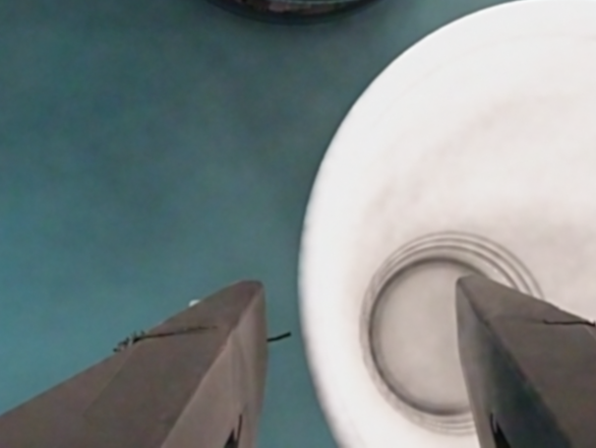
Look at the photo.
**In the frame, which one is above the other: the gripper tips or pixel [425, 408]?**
In the frame, the gripper tips are above pixel [425, 408].

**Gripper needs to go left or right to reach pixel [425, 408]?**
Right, as far as I can tell.

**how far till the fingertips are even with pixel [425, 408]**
That'd be 4 centimeters.

